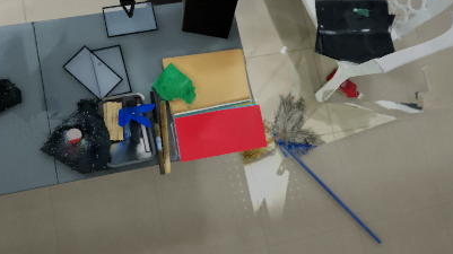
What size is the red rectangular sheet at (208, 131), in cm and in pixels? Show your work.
Physical size ≈ 40.6 cm
Endpoints: (176, 138), (262, 121)
Size in the image = √((262 - 176)² + (138 - 121)²) = 88 px
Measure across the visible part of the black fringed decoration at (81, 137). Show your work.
Physical size ≈ 27.8 cm
Endpoints: (62, 121), (110, 161)
Size in the image = √((110 - 62)² + (161 - 121)²) = 62 px
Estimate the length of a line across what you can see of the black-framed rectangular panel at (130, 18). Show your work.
Physical size ≈ 23.3 cm
Endpoints: (105, 22), (154, 15)
Size in the image = √((154 - 105)² + (22 - 15)²) = 49 px
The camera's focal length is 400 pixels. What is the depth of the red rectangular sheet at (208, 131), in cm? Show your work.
Distance from the camera = focal length × physical size / size in the image = 400 × 40.6 / 88 = 184.5 cm
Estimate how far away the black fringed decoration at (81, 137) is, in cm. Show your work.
Distance from the camera = focal length × physical size / size in the image = 400 × 27.8 / 62 = 179.4 cm
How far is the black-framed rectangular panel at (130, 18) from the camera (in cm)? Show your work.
Distance from the camera = focal length × physical size / size in the image = 400 × 23.3 / 49 = 190.2 cm
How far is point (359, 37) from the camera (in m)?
2.320
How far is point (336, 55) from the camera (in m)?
2.283
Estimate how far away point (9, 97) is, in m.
1.687
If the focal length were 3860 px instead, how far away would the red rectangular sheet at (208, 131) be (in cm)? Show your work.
Distance from the camera = focal length × physical size / size in the image = 3860 × 40.6 / 88 = 1780.9 cm
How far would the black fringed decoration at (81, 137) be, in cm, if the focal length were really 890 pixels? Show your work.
Distance from the camera = focal length × physical size / size in the image = 890 × 27.8 / 62 = 399.1 cm
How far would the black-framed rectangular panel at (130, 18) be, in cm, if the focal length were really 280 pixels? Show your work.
Distance from the camera = focal length × physical size / size in the image = 280 × 23.3 / 49 = 133.1 cm
